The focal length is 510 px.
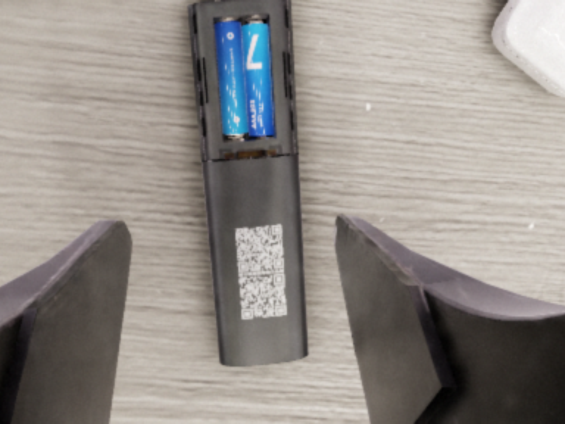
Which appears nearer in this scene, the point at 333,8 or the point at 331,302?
the point at 333,8

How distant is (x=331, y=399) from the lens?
0.247 metres

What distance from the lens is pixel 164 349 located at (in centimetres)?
23.0

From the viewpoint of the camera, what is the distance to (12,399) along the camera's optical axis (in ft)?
0.249

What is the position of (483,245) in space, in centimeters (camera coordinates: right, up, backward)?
(9.2, -1.5, -24.0)

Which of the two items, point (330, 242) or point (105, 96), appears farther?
point (330, 242)

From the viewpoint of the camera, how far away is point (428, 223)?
0.234m

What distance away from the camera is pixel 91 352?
0.371ft

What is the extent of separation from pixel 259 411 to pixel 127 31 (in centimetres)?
17.9

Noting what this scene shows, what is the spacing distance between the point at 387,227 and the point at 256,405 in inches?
4.09

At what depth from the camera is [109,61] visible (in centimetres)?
20.1

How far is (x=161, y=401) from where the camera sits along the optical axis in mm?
235

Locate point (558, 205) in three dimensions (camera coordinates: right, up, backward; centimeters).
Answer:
(12.5, 0.3, -24.1)

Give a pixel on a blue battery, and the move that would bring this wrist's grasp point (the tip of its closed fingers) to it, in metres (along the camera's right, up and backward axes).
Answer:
(234, 106), offset (-0.004, 0.040, -0.052)

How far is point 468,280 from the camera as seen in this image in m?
0.097

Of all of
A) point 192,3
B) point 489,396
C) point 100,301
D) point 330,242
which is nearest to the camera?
point 489,396

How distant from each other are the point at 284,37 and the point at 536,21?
3.71 inches

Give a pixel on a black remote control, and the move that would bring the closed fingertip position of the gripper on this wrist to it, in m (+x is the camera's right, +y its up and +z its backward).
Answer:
[246, 327], offset (0.000, -0.050, -0.071)

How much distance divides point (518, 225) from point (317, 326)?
0.337ft
